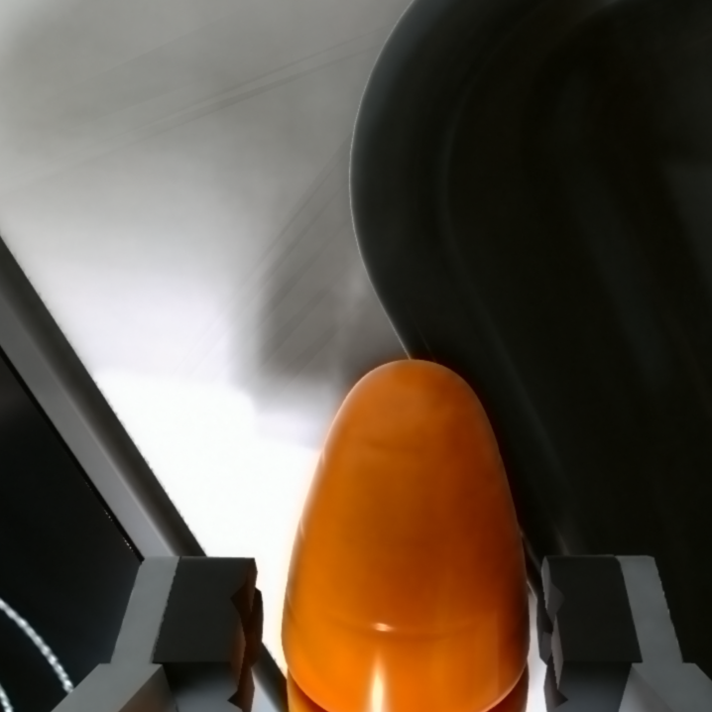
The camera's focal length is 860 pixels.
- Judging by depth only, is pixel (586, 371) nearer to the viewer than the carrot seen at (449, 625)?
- Nope.
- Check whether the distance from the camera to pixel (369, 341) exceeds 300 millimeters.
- Nope.
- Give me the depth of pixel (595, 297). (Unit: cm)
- About 17.8 centimeters from the camera.
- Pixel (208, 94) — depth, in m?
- 0.121 meters, roughly.
